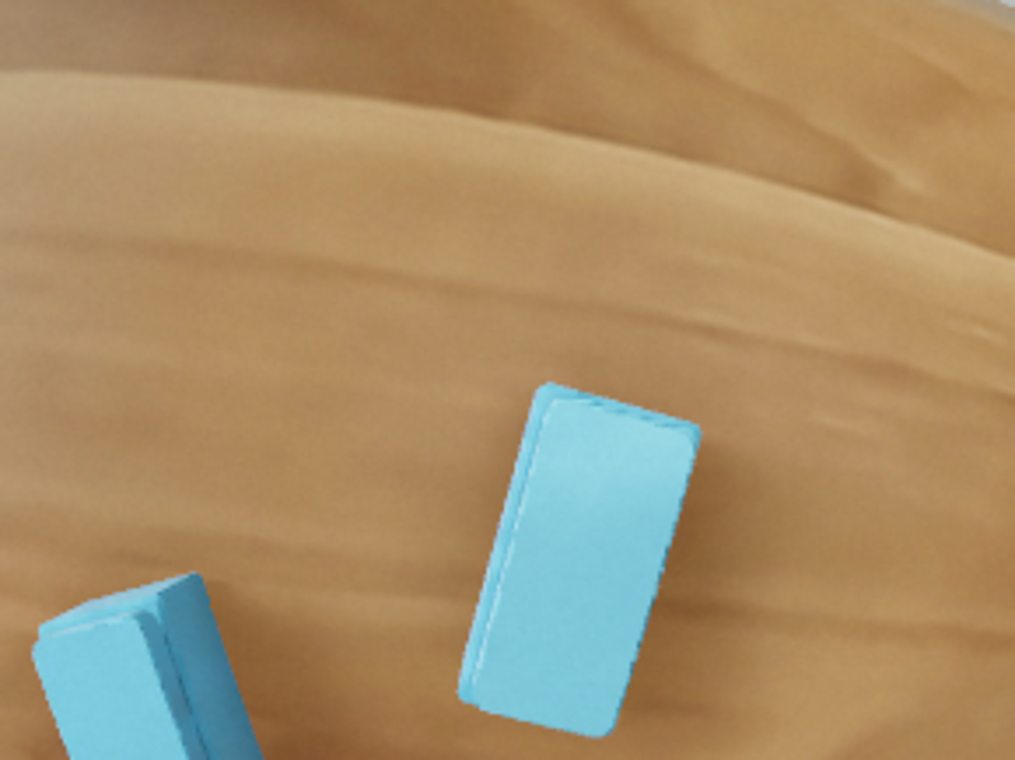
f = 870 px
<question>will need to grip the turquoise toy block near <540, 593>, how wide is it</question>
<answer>approximately 1.9 centimeters</answer>
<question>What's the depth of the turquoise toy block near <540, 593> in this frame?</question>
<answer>approximately 9.8 centimeters</answer>
